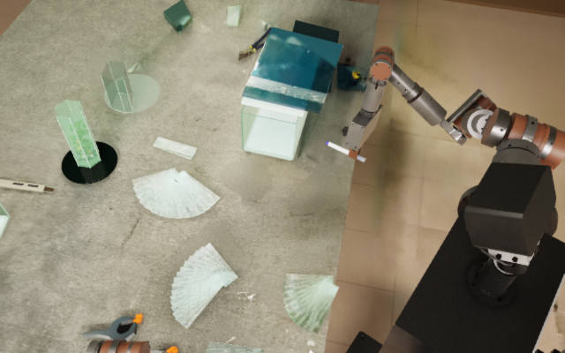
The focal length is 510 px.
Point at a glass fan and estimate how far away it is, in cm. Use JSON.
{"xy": [197, 274], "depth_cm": 143.5}
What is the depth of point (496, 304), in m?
0.753
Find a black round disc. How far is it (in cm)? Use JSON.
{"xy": [70, 170], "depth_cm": 164.3}
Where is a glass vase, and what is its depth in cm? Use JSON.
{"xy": [69, 125], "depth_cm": 149.7}
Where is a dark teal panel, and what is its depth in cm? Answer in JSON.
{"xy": [282, 74], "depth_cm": 166.6}
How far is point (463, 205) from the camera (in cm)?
99.2
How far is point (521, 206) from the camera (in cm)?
59.8
